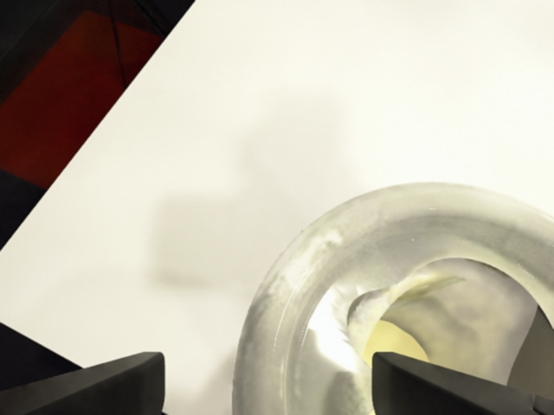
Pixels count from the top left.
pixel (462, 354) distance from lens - 7.0 inches
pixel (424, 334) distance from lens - 7.9 inches
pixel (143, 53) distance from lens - 53.1 inches
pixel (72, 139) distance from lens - 47.8 inches
